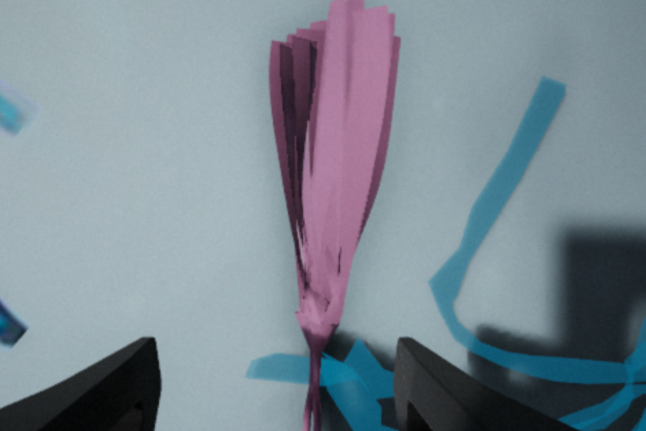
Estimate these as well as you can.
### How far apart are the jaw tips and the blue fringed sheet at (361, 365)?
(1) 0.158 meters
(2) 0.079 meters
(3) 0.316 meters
(2) 0.079 meters

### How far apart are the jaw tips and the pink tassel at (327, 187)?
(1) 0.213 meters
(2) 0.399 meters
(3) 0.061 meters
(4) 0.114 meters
(3) 0.061 meters

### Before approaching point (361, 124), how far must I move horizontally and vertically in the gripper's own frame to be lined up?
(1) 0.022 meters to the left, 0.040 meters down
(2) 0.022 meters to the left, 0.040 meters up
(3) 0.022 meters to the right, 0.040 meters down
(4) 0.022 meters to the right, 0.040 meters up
(4) 0.022 meters to the right, 0.040 meters up

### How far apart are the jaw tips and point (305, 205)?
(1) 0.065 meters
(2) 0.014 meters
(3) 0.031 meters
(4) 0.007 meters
(1) 0.065 meters

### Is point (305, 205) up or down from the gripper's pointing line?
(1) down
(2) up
(2) up

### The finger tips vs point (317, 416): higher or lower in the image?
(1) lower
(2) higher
(2) higher

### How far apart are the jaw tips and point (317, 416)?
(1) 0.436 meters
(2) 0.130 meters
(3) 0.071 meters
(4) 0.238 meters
(3) 0.071 meters

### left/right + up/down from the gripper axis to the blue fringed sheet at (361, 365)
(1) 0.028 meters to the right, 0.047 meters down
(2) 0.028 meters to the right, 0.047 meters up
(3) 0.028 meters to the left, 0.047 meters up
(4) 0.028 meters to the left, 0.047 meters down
(1) 0.028 meters to the right, 0.047 meters down

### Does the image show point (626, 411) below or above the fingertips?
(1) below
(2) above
(1) below

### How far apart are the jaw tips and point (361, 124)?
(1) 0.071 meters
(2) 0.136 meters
(1) 0.071 meters

